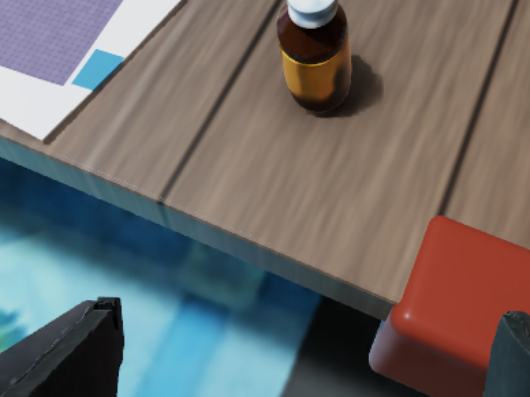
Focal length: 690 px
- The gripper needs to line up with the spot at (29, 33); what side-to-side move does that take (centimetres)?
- 11.4 cm left
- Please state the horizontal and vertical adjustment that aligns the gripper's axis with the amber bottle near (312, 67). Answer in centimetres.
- 0.1 cm left, then 1.3 cm down
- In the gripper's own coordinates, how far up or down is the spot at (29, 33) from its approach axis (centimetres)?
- 1.5 cm down
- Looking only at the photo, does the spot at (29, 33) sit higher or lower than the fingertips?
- Higher
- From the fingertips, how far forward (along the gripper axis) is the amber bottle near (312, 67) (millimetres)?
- 144 mm
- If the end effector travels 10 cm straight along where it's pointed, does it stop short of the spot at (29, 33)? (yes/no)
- Yes
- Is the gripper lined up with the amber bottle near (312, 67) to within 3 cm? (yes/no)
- Yes
